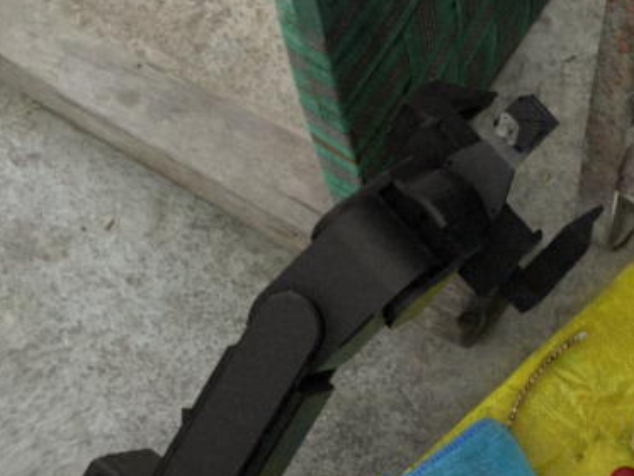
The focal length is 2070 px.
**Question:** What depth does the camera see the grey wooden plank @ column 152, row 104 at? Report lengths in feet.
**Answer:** 5.6

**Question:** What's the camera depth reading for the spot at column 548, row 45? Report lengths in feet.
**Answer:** 5.8

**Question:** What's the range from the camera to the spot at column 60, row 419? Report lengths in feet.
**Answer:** 5.5

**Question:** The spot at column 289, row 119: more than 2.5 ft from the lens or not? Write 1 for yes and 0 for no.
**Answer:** 1

